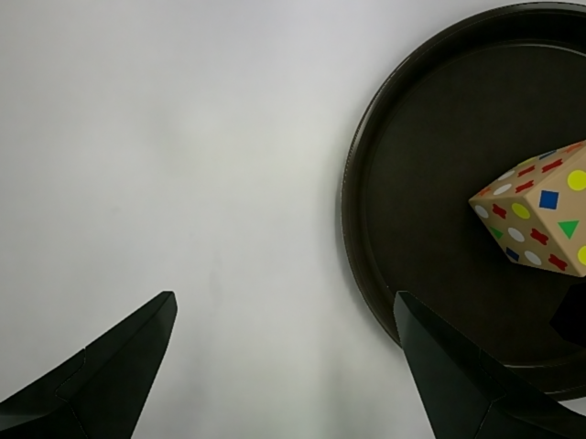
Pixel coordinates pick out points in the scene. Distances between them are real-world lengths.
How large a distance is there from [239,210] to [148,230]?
0.068 m

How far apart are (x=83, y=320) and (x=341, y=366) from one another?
195 millimetres

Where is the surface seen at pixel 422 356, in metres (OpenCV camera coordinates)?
(0.041, 0.044, 0.098)

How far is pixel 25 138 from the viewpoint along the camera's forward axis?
0.223m

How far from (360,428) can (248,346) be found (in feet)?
0.344

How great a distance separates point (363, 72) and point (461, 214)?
0.410ft

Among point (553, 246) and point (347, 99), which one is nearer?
point (553, 246)

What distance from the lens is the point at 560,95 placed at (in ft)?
0.721

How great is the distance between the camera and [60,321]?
227mm

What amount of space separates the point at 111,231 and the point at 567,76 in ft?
1.147

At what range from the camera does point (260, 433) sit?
23.0 centimetres

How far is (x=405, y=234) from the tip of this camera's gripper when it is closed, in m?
0.134

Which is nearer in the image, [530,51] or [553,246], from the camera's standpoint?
[553,246]

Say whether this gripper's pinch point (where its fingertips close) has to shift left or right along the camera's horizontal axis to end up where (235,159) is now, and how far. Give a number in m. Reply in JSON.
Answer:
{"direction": "left", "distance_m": 0.039}

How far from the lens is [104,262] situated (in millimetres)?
226

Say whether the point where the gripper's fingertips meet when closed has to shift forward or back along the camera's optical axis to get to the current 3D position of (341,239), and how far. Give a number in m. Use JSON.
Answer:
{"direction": "forward", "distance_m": 0.105}

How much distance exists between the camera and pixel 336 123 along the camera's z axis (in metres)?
0.223

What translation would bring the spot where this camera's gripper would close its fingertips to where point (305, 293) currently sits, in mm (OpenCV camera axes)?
(12, 22, 106)

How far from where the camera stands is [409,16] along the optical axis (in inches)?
8.70

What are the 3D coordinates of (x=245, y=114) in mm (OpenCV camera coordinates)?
(-34, -77, 223)

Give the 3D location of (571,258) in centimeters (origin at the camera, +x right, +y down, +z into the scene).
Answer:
(15.2, 2.1, 16.6)

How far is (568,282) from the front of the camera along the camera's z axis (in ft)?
0.734

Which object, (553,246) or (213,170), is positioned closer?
(553,246)

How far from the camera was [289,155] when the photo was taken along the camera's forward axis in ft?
0.734

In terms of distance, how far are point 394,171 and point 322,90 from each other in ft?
0.258
